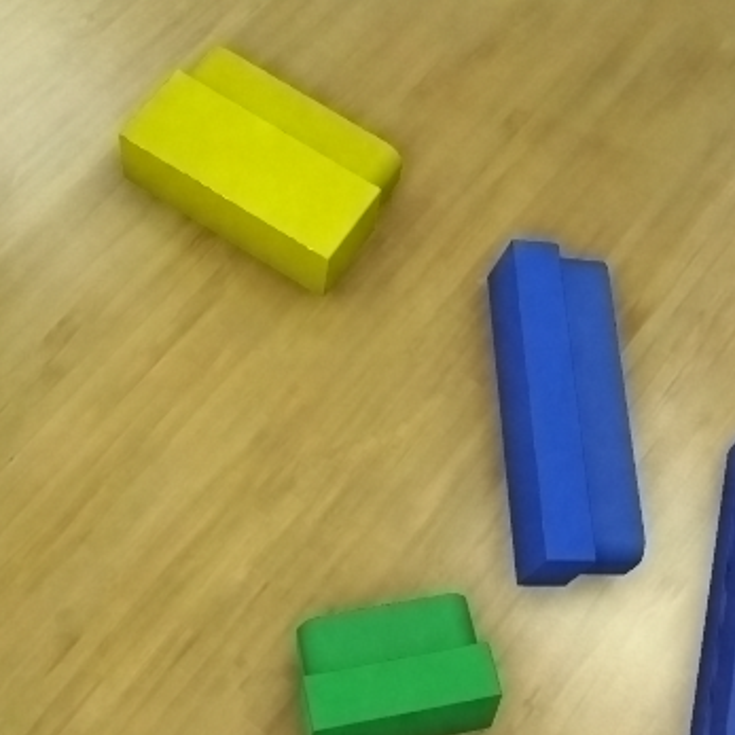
[request] Work out how far the point at (x=428, y=155) is from the camera's viewpoint. [cm]
[reply] 60.3 cm
[request] What distance separates the point at (x=551, y=560) from the point at (x=428, y=155)? [cm]
[reply] 19.1 cm
[request] Identify the one closer to the camera: the point at (x=58, y=130) or the point at (x=551, y=560).
[reply] the point at (x=551, y=560)
